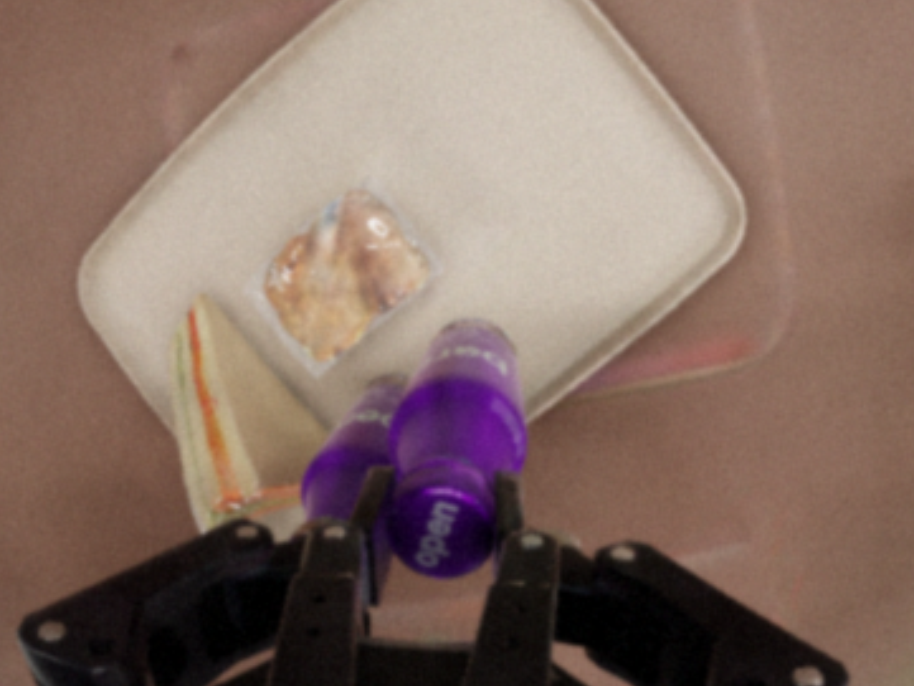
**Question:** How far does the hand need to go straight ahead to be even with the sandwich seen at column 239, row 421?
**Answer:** I'd say 12.6 centimetres.

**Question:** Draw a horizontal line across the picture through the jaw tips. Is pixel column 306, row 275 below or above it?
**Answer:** In the picture, pixel column 306, row 275 is above the jaw tips.

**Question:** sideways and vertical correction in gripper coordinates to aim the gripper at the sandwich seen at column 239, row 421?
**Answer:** It's 11.7 centimetres left and 2.2 centimetres down in the gripper's frame.

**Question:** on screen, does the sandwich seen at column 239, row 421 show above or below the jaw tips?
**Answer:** In the image, the sandwich seen at column 239, row 421 is above the jaw tips.

